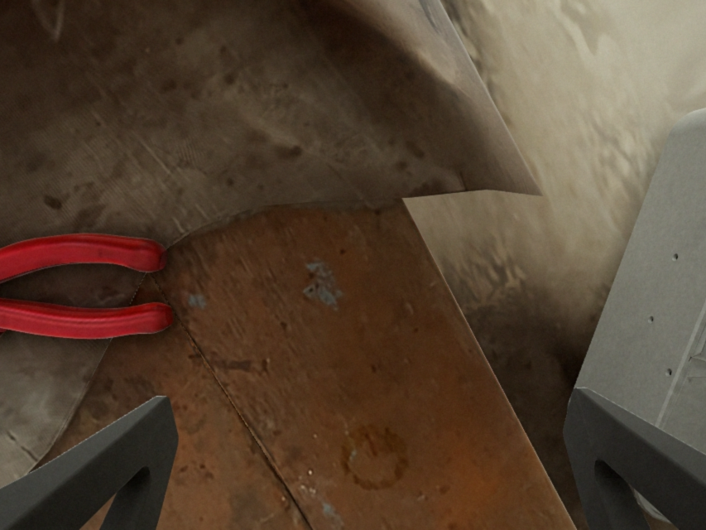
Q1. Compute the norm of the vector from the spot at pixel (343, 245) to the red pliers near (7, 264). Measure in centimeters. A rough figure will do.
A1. 19 cm

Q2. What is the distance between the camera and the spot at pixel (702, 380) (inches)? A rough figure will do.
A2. 21 in

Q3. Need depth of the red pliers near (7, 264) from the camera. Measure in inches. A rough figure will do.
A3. 11 in

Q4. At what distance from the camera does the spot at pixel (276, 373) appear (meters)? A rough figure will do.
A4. 0.30 m

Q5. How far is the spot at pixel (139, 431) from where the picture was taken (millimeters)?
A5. 95 mm

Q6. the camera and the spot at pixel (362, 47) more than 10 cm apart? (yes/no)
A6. Yes

